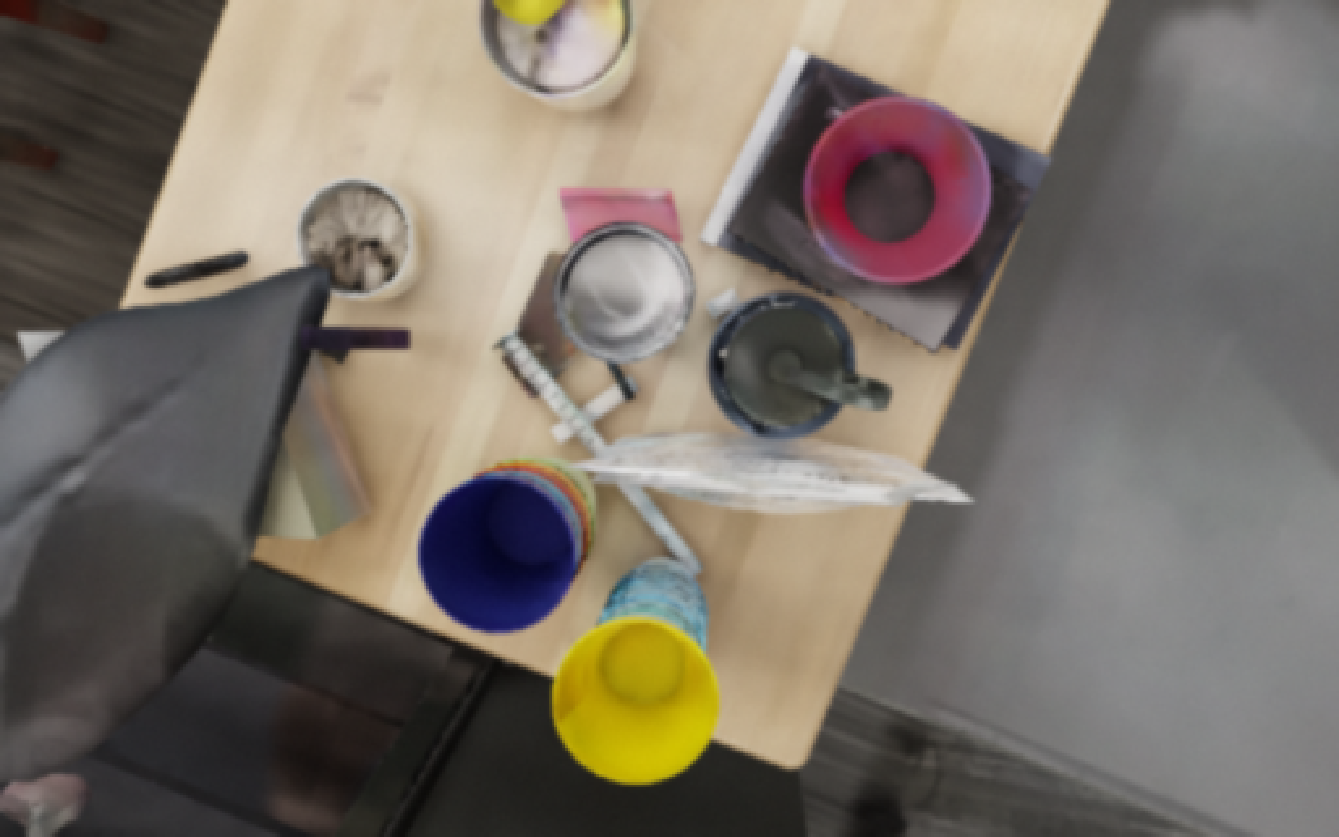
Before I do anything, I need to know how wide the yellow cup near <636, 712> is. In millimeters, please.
86 mm.
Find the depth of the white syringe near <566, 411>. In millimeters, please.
1036 mm.
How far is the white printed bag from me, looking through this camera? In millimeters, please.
813 mm.
